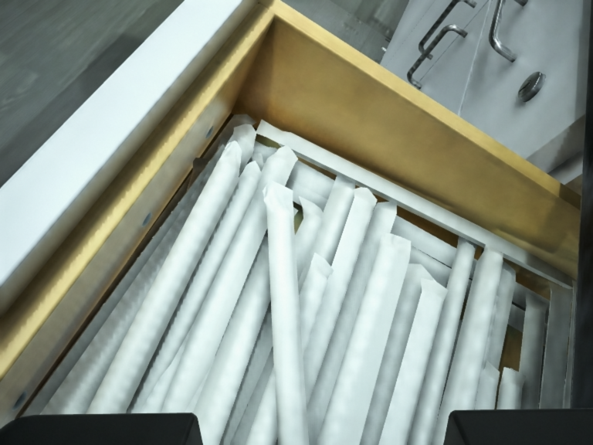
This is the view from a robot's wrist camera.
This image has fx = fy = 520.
[request] Which one is closer to the lens, the wrapped straw at pixel (281, 311) or the point at (64, 185), in this image? Format: JSON
[reply] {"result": "point at (64, 185)"}
[request] Which one is closer to the lens, the point at (526, 260) or the point at (90, 198), in this image? Format: JSON
[reply] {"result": "point at (90, 198)"}
[request] Which one is closer to the lens, the point at (350, 334) or the point at (24, 305), in this image? Format: JSON
[reply] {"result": "point at (24, 305)"}
[request] Which one is closer to the lens, the point at (367, 15) or the point at (18, 133), in this image? Format: JSON
[reply] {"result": "point at (18, 133)"}
[request] The wrapped straw at pixel (281, 311) is how far from the point at (18, 133)? (in millimetres) Format: JSON
[reply] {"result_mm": 1001}
